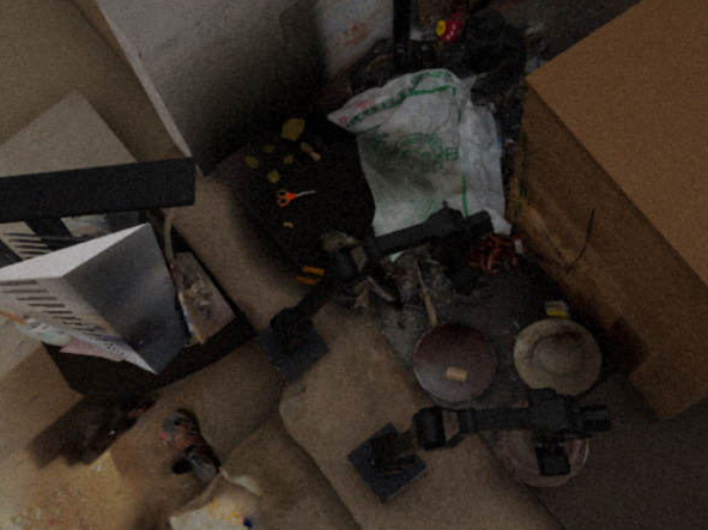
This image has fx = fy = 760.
Of the two, the cream round disc at (558,345) and the surface at (244,223), the farther is the surface at (244,223).
In this image, the depth of the maroon round disc at (430,355) is roughly 6.4 feet.
The surface at (225,298) is farther from the camera than the surface at (466,231) by 1.6 feet.
The surface at (430,107) appears at a camera distance of 7.1 feet.
Comparing how far the surface at (570,448) and the surface at (76,279) are from the camera, the nearer is the surface at (76,279).
A string stretched from the surface at (76,279) to the cream round disc at (558,345) would measure 3.8 feet.
Measured from the camera, the surface at (403,479) is 6.1 feet away.
